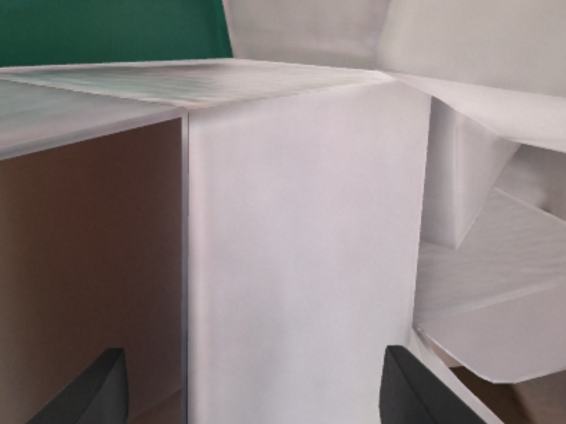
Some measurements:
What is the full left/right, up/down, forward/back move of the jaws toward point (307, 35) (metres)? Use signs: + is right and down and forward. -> [0.014, -0.036, 0.097]
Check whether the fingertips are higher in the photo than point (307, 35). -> No.
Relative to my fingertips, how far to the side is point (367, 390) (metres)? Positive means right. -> 0.030
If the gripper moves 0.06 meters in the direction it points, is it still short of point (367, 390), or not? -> No.
